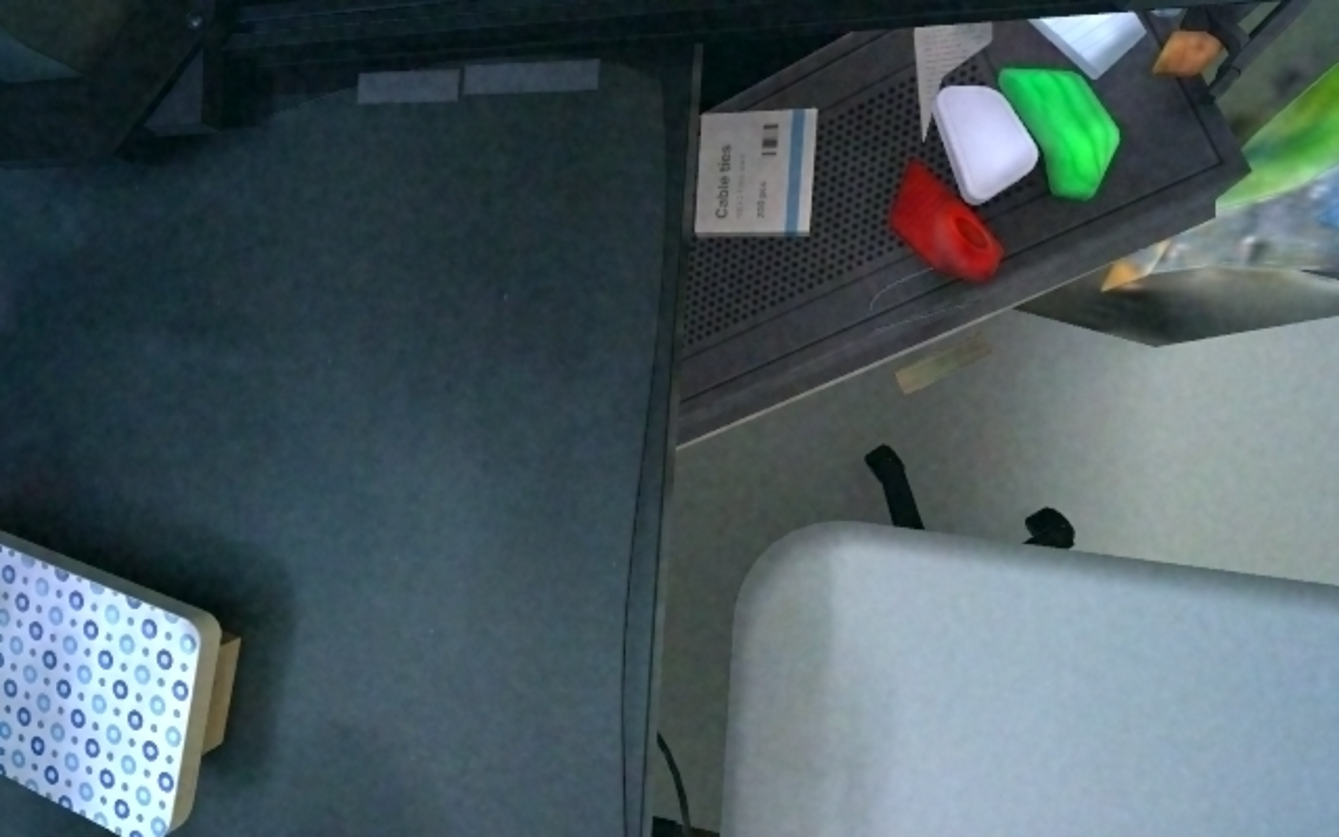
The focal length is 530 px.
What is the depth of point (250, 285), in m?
0.275
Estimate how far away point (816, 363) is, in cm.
36.8
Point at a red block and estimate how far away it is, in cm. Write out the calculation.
Pixel: (915, 216)
Edge pixels: (899, 190), (991, 276)
Size in the image = √((991 - 899)² + (276 - 190)²) = 126 px
Real size ≈ 8.0 cm
Distance = focal length × real size / size in the image = 530 × 8.0 / 126 = 33.7 cm
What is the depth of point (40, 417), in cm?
30.6
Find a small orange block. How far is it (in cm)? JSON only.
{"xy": [1181, 61], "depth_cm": 31.1}
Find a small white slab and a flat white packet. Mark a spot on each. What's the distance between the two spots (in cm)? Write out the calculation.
Small white slab: at (973, 155), depth ≈ 32.9 cm
Flat white packet: at (741, 151), depth ≈ 35.9 cm
Offset in the image plane ≈ 14.2 cm
Depth offset = 35.9 - 32.9 = 3.0 cm
Straight-line distance = √(offset in the image plane² + depth offset²) = √(14.2² + 3.0²) = 14.5 cm
